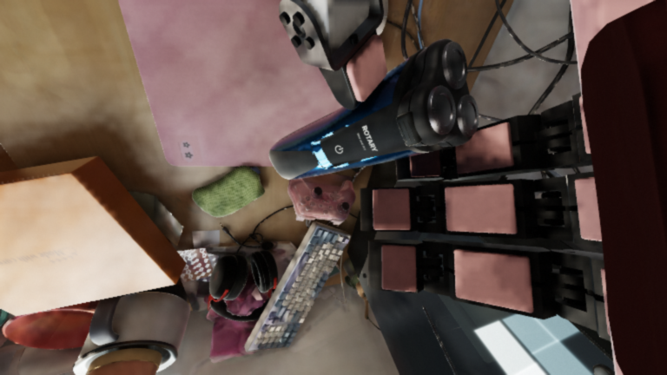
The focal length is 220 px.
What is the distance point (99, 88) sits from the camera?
30.7 cm

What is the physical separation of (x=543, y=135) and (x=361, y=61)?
0.318ft

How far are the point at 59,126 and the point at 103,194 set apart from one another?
0.390ft

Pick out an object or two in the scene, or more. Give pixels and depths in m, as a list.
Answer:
- pale orange box (73,231): 0.330 m
- electric shaver (412,125): 0.094 m
- black headphones (264,270): 0.505 m
- white blue keyboard (307,285): 0.598 m
- pink game controller (313,201): 0.426 m
- green cloth (236,185): 0.431 m

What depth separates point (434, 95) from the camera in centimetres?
9.2

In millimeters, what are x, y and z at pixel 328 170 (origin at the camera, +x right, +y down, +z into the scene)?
(-3, -11, 146)

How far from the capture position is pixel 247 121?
0.384 meters

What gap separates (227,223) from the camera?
0.505m

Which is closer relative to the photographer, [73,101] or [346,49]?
[346,49]

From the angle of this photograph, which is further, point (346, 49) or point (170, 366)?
point (170, 366)

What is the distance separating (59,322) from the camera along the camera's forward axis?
57.0 cm

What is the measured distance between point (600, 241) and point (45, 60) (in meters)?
0.540

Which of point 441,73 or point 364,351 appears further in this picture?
point 364,351

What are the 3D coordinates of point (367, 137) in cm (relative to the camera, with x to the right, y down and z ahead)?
(1.8, -2.7, 11.6)

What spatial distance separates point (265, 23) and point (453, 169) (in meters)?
0.332

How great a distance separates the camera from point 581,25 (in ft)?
0.036

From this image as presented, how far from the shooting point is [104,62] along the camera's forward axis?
11.57 inches

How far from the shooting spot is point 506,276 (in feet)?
0.322
